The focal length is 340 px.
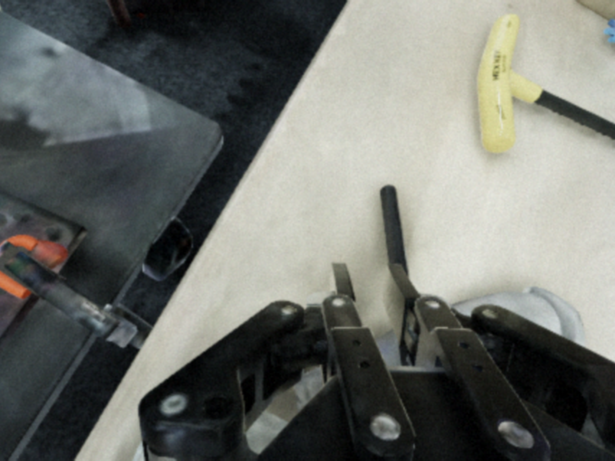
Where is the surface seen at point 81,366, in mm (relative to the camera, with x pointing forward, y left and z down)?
(878, 576, 347)

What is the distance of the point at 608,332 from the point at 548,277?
5.3cm

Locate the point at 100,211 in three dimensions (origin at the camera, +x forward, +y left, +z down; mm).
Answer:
(289, 174, -16)

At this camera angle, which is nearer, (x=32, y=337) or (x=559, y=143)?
(x=32, y=337)

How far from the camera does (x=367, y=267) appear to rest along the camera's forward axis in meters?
0.20

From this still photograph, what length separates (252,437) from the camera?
128 mm

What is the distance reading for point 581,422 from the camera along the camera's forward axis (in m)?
0.10

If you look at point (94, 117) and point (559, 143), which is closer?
point (559, 143)

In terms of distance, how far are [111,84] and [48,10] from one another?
126.2 centimetres

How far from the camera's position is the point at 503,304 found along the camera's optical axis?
0.19 metres

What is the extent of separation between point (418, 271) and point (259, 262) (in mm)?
96

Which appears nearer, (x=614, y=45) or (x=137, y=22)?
(x=614, y=45)

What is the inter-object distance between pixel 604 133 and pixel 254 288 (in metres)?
0.31

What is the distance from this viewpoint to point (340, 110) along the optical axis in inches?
9.08

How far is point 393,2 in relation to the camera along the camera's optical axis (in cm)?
27.8

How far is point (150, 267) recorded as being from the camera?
288 mm

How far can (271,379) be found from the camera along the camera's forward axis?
116mm

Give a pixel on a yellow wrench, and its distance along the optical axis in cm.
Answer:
[494, 97], 23.9 cm
